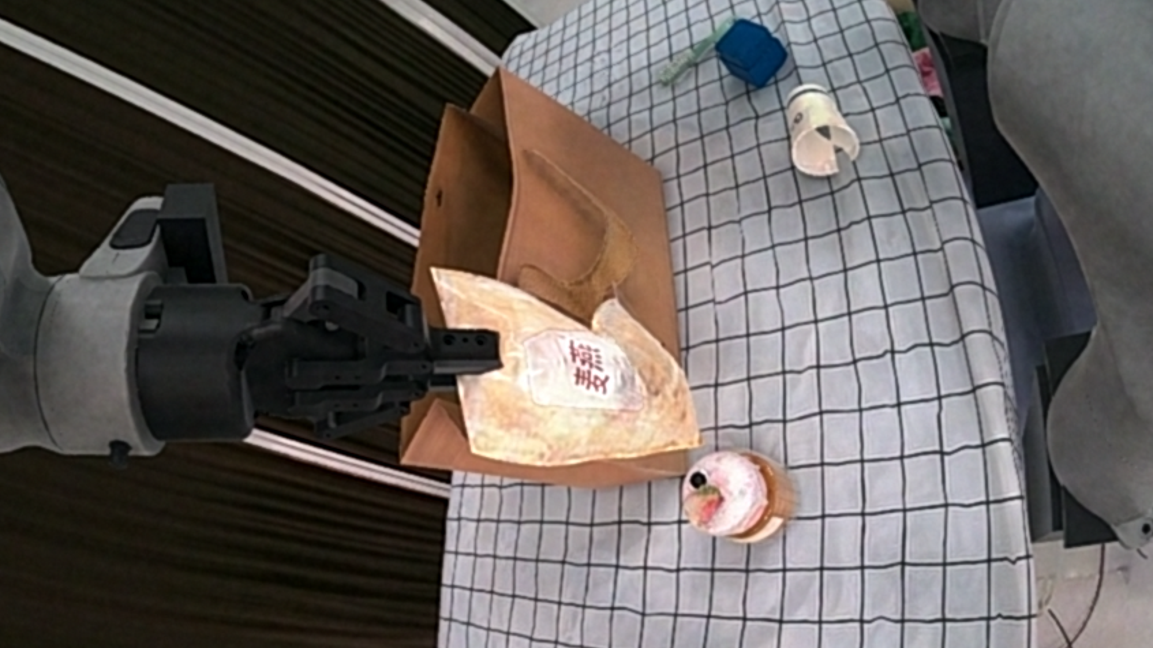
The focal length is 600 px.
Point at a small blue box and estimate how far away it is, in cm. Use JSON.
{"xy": [763, 53], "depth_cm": 63.6}
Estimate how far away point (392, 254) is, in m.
1.16
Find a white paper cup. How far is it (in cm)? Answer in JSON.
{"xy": [812, 107], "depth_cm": 54.0}
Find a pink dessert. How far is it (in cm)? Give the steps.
Position in the image: (738, 483)
Endpoints: (725, 451), (725, 534)
Size in pixels = 534 - 451 = 83 px
Real size ~ 6.7 cm
Depth = focal length * real size / size in pixels = 600 * 6.7 / 83 = 48.4 cm
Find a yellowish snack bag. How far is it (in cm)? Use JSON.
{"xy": [516, 408], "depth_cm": 28.4}
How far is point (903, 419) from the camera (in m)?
0.46
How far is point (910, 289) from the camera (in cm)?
48.3
